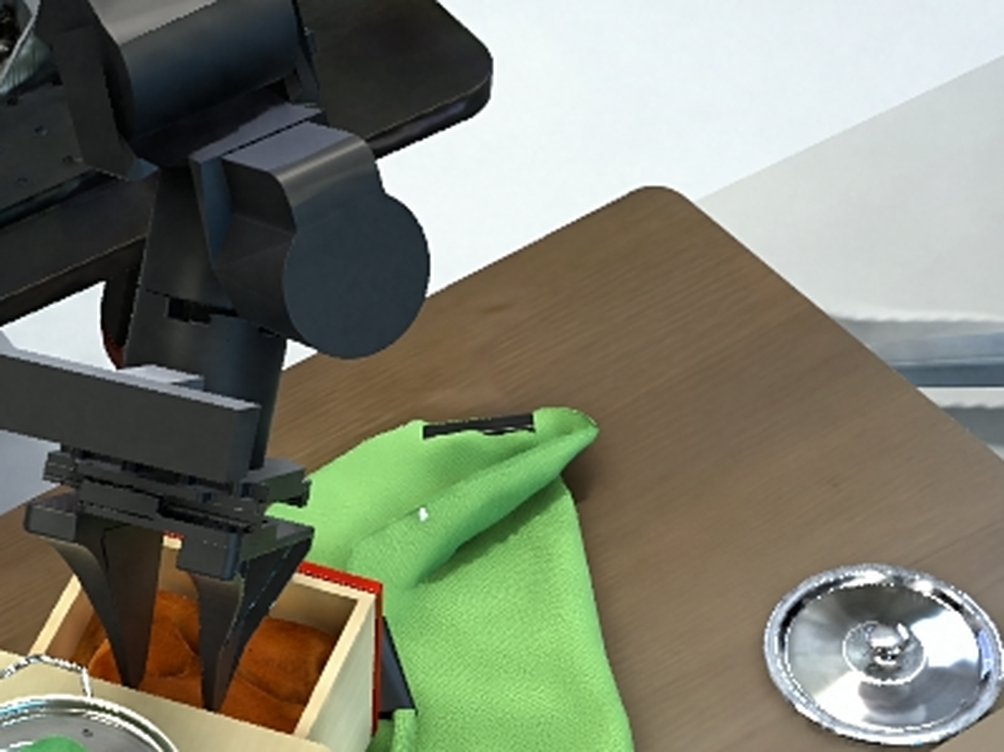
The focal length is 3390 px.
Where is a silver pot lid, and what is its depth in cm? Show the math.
Position in the image: (944, 677)
Edge pixels: (765, 656), (1003, 656)
Span in the image = 1003 − 765 = 238 px
Actual span ≈ 9.8 cm
Distance = focal length × actual span / span in the image = 3390 × 9.8 / 238 = 139.6 cm
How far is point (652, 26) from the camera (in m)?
2.801
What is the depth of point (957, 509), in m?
1.455
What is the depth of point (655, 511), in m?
1.457
